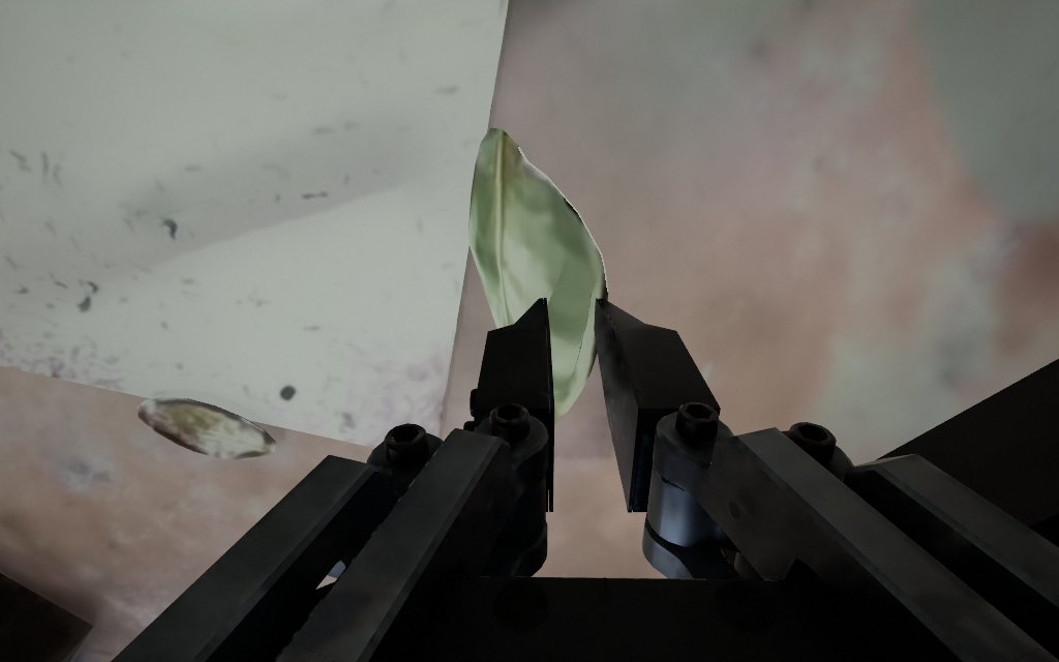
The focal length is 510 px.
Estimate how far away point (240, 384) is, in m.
0.235
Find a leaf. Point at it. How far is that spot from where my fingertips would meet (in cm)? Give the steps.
Where the fingertips would meet: pixel (569, 306), depth ≈ 13.4 cm
Leaf: pixel (178, 424), depth ≈ 24.3 cm
Forward = object depth - fingertip depth = 24.3 - 13.4 = 10.9 cm
Right of the fingertips ≈ -17.7 cm
Down from the fingertips ≈ 5.1 cm
Total distance = √(forward² + right² + down²) = √(10.9² + (-17.7)² + 5.1²) = 21.4 cm
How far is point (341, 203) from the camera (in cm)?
19.5
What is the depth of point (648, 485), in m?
0.081
